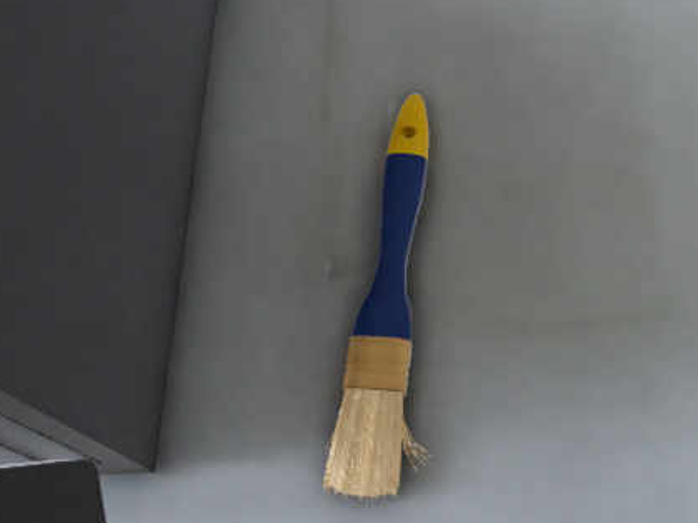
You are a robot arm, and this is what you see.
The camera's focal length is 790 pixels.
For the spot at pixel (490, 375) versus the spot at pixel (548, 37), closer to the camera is the spot at pixel (490, 375).
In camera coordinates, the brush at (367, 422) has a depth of 0.324 m.
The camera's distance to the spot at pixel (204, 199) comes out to 0.405 m.
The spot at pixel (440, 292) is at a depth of 0.358 m.
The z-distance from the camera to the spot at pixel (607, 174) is 0.371 m.
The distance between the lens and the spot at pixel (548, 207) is 0.368 m.
